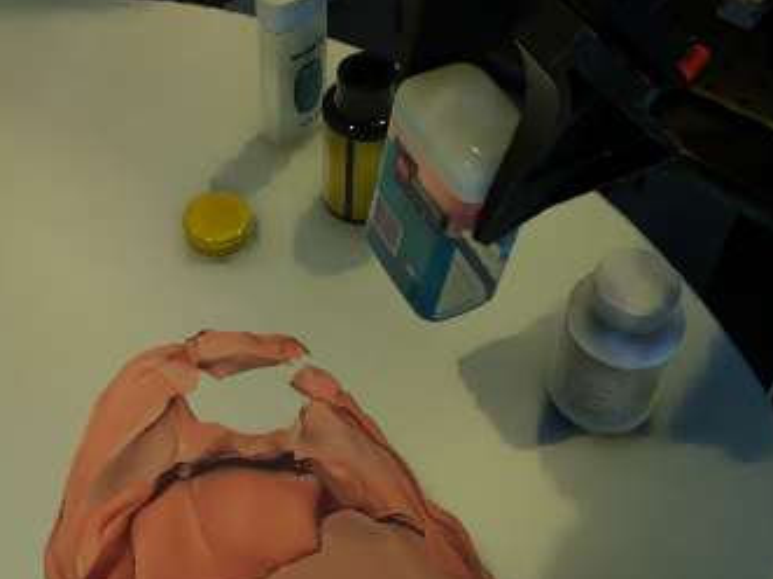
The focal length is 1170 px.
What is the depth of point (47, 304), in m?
0.668
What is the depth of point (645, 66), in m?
0.415
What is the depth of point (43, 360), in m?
0.643
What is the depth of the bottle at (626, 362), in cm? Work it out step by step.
Physical size ≈ 5.3 cm
Edge pixels: (558, 341), (665, 375)
Size in the image = √((665 − 558)² + (375 − 341)²) = 112 px
Depth = focal length × physical size / size in the image = 1170 × 5.3 / 112 = 55.4 cm
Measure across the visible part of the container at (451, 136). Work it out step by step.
Physical size ≈ 10.6 cm
Edge pixels: (422, 317), (478, 67)
Size in the image = √((478 − 422)² + (317 − 67)²) = 256 px
